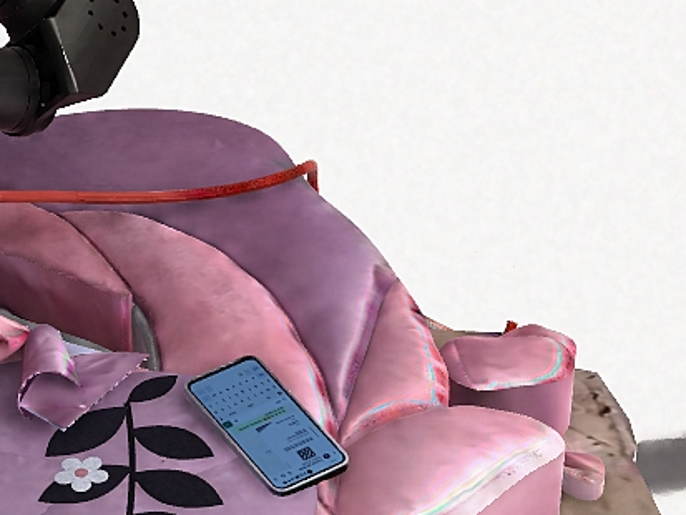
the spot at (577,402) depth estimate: 8.9 feet
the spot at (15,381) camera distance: 8.5 feet
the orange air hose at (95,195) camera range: 8.8 feet
